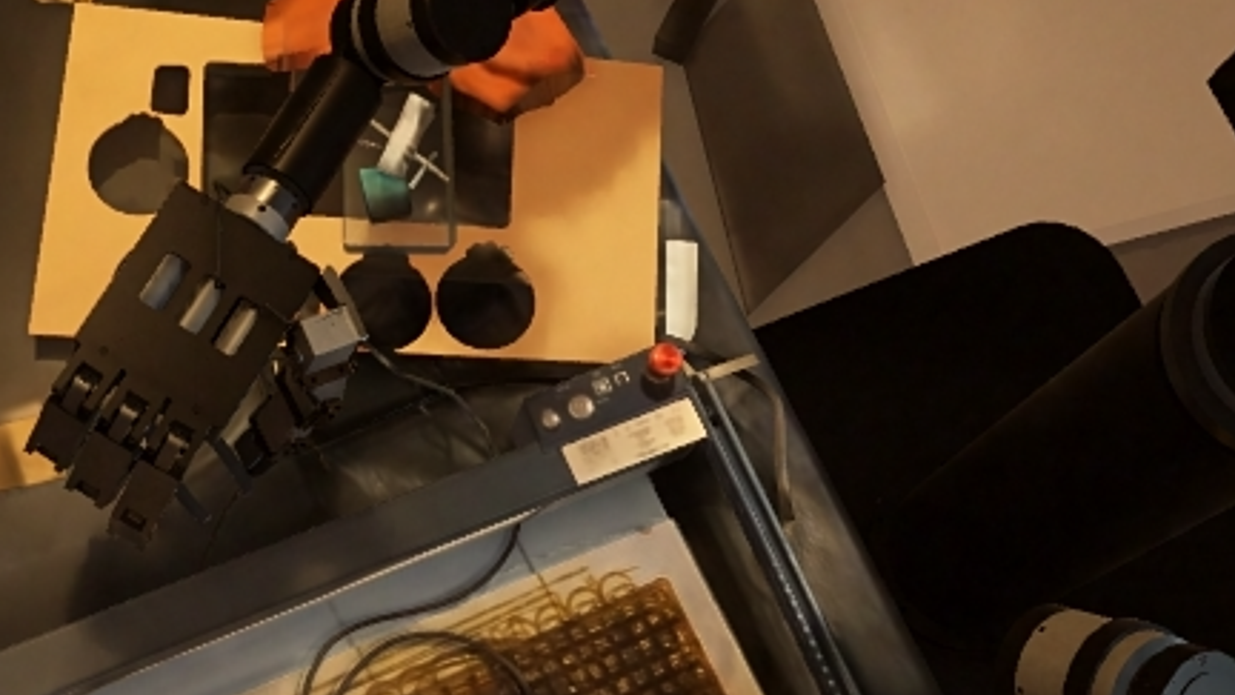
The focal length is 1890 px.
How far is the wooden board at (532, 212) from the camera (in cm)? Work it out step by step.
Actual size: about 18.7 cm
Edges: (525, 359), (537, 109)
Apparent size = sqrt((537 - 525)^2 + (359 - 109)^2) = 250 px
Distance from the camera = focal length * actual size / apparent size = 1890 * 18.7 / 250 = 141.4 cm
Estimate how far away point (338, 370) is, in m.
1.15
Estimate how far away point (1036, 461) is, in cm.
147.0
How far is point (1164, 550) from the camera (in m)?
1.83
